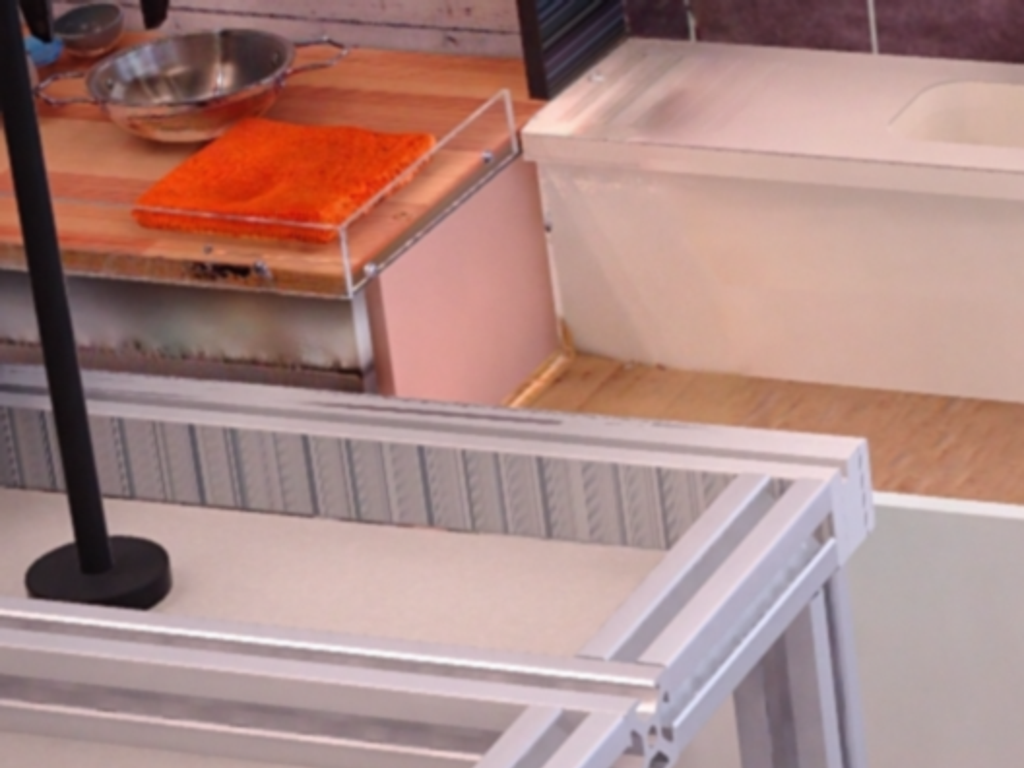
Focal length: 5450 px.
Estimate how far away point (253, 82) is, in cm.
260.5
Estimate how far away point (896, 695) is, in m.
2.456
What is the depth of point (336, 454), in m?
2.264
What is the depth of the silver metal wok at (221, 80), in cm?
255.2
